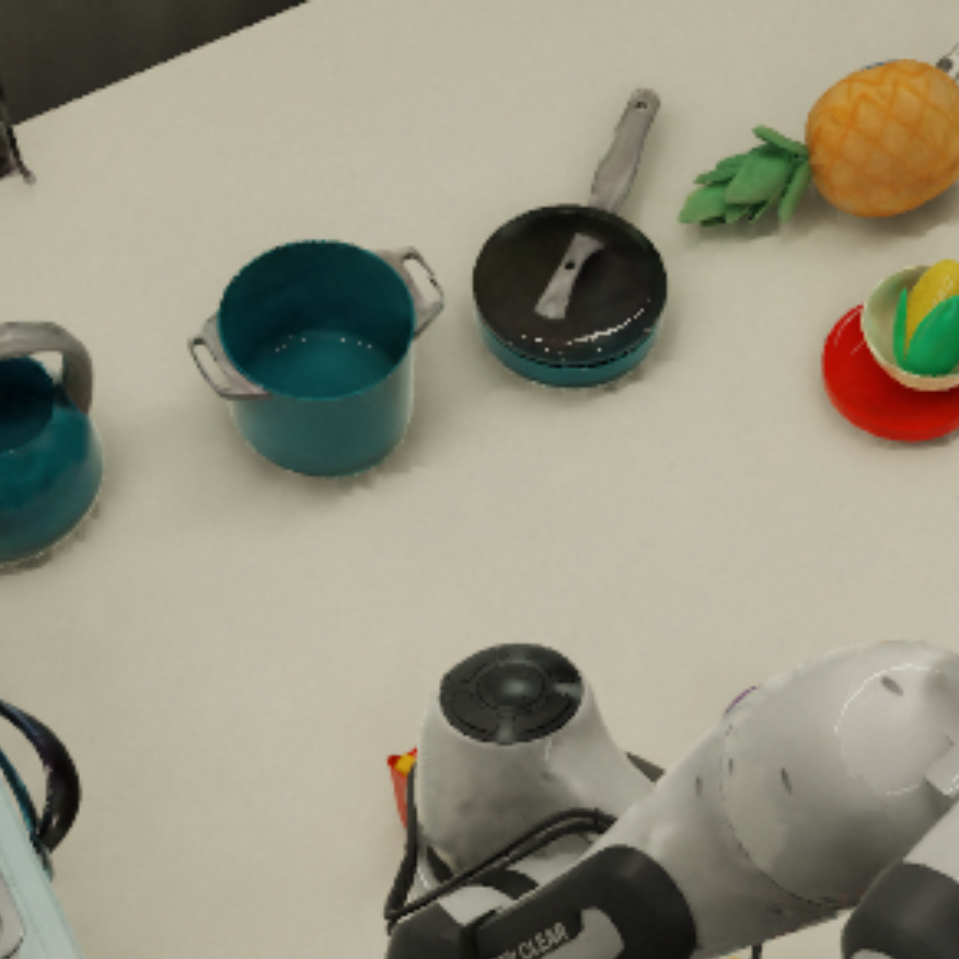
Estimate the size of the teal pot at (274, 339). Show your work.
Physical span ≈ 13.2 cm
Opposite edges: (274, 462), (340, 240)
Span in the image = √((340 - 274)² + (462 - 240)²) = 232 px
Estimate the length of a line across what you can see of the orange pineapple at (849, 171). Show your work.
Physical span ≈ 7.3 cm
Opposite edges: (820, 98), (867, 216)
Span in the image = √((867 - 820)² + (216 - 98)²) = 127 px
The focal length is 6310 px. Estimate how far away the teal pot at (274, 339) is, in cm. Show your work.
Distance from the camera = focal length × physical span / span in the image = 6310 × 13.2 / 232 = 359.0 cm
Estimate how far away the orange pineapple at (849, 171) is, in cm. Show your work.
Distance from the camera = focal length × physical span / span in the image = 6310 × 7.3 / 127 = 362.7 cm
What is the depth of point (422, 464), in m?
3.614
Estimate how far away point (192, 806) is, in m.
3.499
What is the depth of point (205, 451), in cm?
362.0
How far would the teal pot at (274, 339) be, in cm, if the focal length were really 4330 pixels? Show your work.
Distance from the camera = focal length × physical span / span in the image = 4330 × 13.2 / 232 = 246.4 cm
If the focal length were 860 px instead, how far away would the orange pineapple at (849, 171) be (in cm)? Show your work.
Distance from the camera = focal length × physical span / span in the image = 860 × 7.3 / 127 = 49.4 cm
